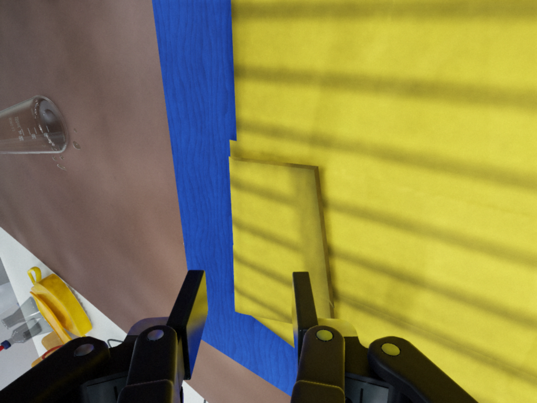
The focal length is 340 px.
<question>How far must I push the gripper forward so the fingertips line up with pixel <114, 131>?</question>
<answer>about 0.309 m</answer>
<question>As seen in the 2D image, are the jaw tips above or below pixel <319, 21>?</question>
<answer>below</answer>
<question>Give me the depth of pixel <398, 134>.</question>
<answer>about 0.135 m</answer>
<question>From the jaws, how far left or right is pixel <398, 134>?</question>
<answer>right: 0.059 m</answer>
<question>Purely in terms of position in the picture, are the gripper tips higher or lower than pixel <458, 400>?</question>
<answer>higher</answer>
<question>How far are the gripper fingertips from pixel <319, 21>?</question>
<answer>about 0.114 m</answer>
